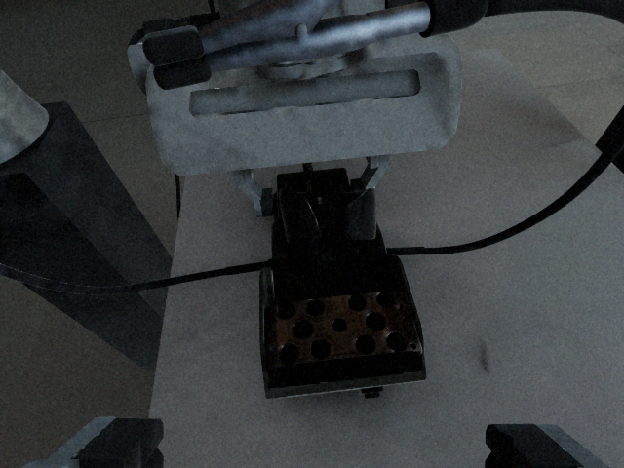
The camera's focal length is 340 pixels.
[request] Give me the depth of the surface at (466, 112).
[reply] approximately 0.379m
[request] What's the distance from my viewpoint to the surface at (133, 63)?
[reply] approximately 0.207m
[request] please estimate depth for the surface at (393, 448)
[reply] approximately 0.191m
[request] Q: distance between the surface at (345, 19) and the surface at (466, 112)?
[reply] approximately 0.367m
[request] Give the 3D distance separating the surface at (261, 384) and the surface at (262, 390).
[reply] approximately 0.004m
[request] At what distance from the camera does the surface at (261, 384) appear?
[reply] approximately 0.216m
